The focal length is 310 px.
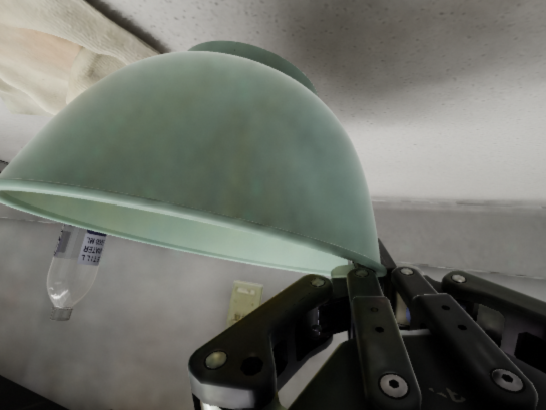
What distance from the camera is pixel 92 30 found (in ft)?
0.70

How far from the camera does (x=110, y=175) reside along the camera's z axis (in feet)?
0.27

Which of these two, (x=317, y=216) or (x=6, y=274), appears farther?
(x=6, y=274)

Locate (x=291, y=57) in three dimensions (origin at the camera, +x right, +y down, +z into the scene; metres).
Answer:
(0.014, -0.105, 0.223)

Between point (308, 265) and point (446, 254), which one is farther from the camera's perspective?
point (446, 254)

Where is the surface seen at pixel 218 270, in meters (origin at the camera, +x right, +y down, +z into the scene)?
(-0.112, 0.142, 0.685)

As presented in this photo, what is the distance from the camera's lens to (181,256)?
746mm

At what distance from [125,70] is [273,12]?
0.11m

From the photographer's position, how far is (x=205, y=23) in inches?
8.26

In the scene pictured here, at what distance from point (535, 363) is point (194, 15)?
0.810 ft

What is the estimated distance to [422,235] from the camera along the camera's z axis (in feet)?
1.59

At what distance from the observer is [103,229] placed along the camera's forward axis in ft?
0.64

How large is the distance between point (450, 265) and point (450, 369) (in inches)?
17.65

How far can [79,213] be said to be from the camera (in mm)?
179

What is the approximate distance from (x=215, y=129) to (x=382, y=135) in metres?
0.25

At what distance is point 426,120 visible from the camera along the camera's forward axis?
262 millimetres

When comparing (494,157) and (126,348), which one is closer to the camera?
(494,157)
